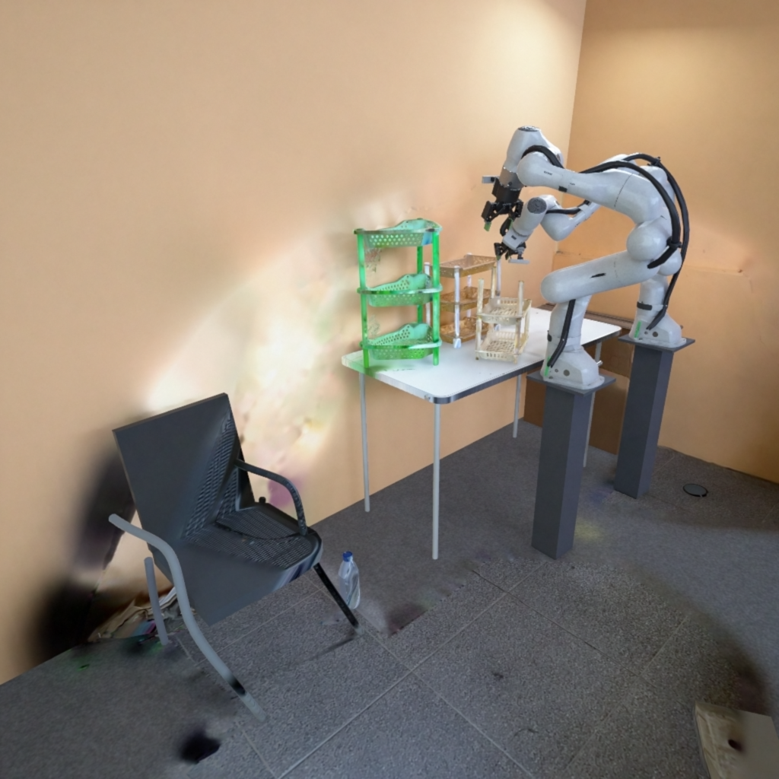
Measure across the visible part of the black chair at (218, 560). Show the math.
Real size ~ 52.6 cm
Edges: (149, 593), (305, 520)
Size in pixels = sqrt((305 - 149)**2 + (593 - 520)**2) = 172 px
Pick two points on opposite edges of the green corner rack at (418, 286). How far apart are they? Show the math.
Real size ~ 53.7 cm
Edges: (397, 224), (401, 358)
Size in pixels = sqrt((401 - 397)**2 + (358 - 224)**2) = 134 px
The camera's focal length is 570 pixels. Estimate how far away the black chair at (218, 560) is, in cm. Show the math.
Distance = focal length * real size / size in pixels = 570 * 52.6 / 172 = 174.3 cm
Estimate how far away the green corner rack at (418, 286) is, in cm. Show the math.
Distance = focal length * real size / size in pixels = 570 * 53.7 / 134 = 228.4 cm
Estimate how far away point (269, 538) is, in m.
1.788
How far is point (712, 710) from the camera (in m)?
1.606
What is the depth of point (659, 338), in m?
2.359
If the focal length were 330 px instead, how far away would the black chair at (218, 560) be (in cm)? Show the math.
Distance = focal length * real size / size in pixels = 330 * 52.6 / 172 = 100.9 cm
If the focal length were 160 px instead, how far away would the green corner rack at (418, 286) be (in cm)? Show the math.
Distance = focal length * real size / size in pixels = 160 * 53.7 / 134 = 64.1 cm
